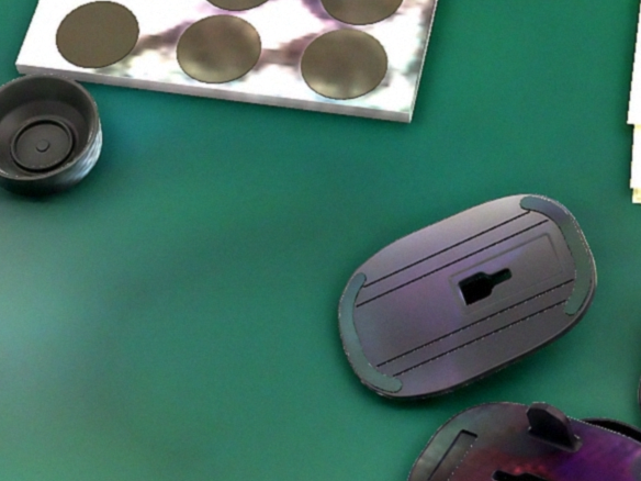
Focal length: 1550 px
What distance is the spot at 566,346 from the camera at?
Somewhere near 76.5 cm.
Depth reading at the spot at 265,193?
The depth is 82.4 cm.
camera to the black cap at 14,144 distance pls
I'd say 84.5 cm.
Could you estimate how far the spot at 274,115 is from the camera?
Approximately 85.0 cm.
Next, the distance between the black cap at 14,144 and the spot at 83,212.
~5.8 cm
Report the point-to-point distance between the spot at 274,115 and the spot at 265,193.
Just about 5.1 cm.
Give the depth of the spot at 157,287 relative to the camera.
Roughly 80.0 cm.
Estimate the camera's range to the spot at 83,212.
Roughly 82.7 cm from the viewpoint.
